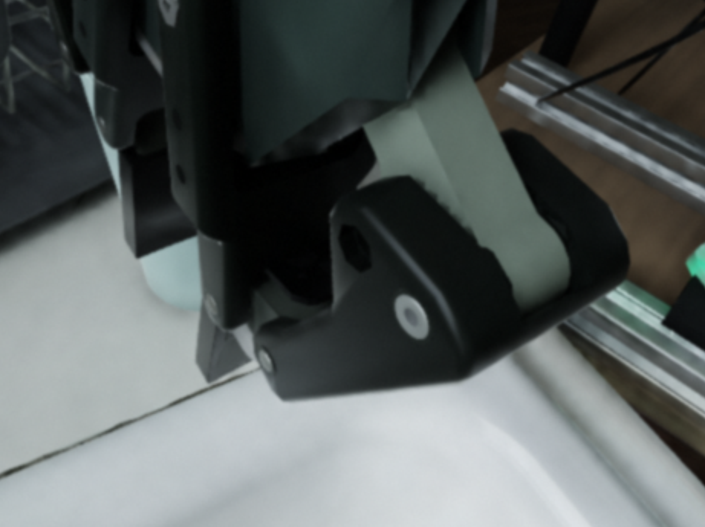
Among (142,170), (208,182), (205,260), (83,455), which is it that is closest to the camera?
(208,182)

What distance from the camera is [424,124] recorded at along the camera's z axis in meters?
0.071

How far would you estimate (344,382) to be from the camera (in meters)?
0.089

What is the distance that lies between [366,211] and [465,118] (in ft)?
0.050

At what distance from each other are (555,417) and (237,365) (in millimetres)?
179

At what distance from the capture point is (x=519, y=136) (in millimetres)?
81

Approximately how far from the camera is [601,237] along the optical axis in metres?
0.075

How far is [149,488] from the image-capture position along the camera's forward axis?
248 mm

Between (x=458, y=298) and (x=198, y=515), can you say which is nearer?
(x=458, y=298)

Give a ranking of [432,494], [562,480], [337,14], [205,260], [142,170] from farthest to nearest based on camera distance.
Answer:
[432,494] > [562,480] > [142,170] > [205,260] > [337,14]

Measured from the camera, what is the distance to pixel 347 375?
0.286 ft

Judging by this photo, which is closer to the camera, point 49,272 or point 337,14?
point 337,14

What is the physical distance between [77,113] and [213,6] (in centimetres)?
32.9

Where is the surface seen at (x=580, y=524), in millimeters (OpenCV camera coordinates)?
(87, 101, 269)

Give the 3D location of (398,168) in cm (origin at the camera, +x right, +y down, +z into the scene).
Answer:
(0.5, -1.1, 7.7)

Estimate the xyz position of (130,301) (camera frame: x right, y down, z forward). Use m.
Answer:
(-0.107, 0.018, 0.319)

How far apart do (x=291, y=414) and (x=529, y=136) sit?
0.214 metres

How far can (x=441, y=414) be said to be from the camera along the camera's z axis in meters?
0.294

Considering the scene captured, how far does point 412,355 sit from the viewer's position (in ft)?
0.237

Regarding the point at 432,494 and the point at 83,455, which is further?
the point at 432,494

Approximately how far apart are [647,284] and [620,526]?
0.278 meters

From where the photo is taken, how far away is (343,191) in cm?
11.6

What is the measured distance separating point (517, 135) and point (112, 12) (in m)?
0.066
